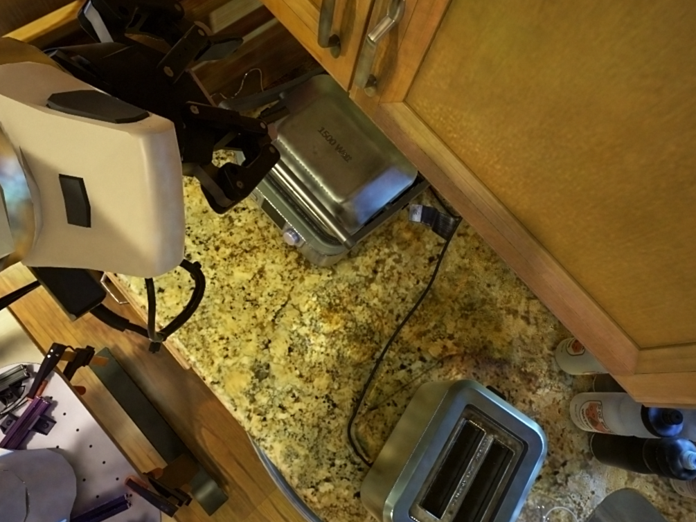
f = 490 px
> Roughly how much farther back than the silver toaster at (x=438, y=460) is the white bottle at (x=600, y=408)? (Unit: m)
The gap is 0.148 m.
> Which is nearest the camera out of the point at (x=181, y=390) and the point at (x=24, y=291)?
The point at (x=24, y=291), I think.
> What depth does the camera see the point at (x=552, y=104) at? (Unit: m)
Its depth is about 0.336 m.
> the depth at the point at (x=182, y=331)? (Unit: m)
0.909 m or so.
